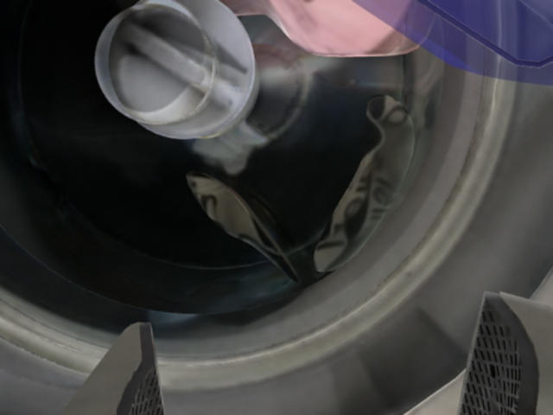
Depth estimate for the beige printed cloth @ (x=361, y=204), please. Answer: About 45.8cm
Tell me the distance from the camera to the surface at (x=39, y=67). Answer: About 54.9cm
Can you measure the surface at (x=535, y=354) to the surface at (x=167, y=101)? Answer: About 28.2cm
